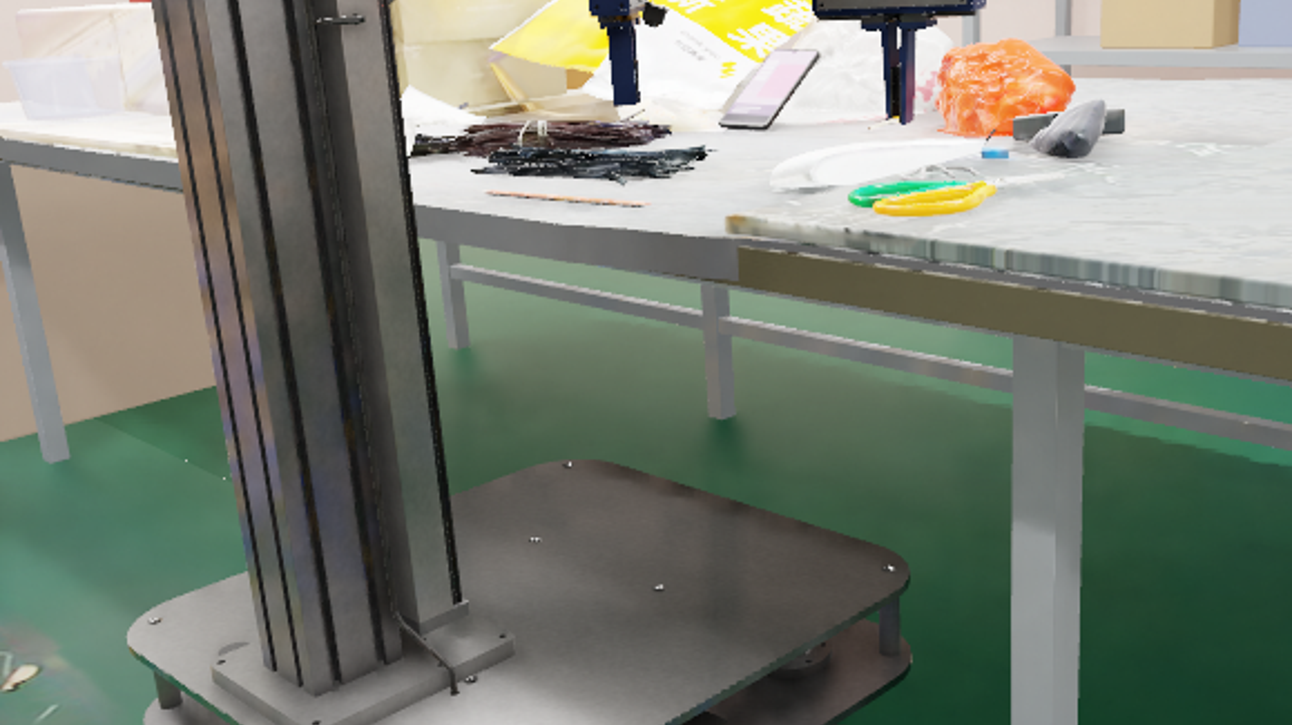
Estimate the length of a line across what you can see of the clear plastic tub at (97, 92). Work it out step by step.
Physical span ~ 10.2 cm
Edge pixels: (61, 56), (66, 120)
Span in the image = sqrt((66 - 61)**2 + (120 - 56)**2) = 64 px
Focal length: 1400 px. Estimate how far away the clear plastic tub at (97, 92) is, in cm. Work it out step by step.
Depth = focal length * physical span / span in the image = 1400 * 10.2 / 64 = 223.1 cm
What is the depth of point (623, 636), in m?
1.163
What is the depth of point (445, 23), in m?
1.981
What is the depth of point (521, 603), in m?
1.235
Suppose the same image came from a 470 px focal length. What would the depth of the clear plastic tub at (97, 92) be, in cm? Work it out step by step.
Depth = focal length * physical span / span in the image = 470 * 10.2 / 64 = 74.9 cm
